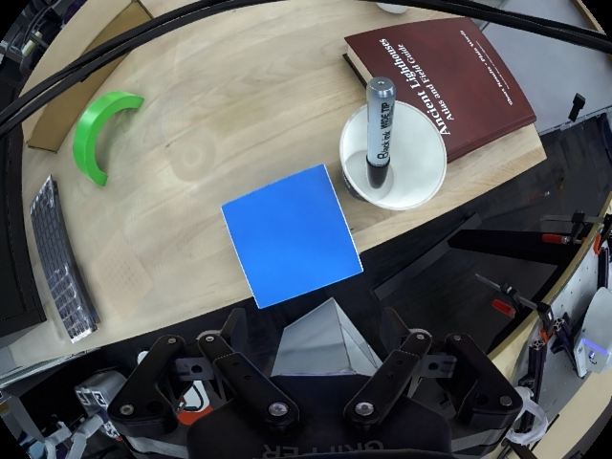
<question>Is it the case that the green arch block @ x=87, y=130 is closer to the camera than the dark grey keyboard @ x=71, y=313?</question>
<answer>yes</answer>
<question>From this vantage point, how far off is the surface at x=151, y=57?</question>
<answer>28 centimetres or so.</answer>
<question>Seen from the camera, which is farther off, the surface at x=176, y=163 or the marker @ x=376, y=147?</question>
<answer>I think the surface at x=176, y=163.</answer>
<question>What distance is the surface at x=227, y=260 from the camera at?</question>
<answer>29 centimetres.</answer>
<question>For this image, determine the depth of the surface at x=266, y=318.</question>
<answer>It's roughly 118 centimetres from the lens.</answer>
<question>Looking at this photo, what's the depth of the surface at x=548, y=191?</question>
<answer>110 centimetres from the camera.</answer>
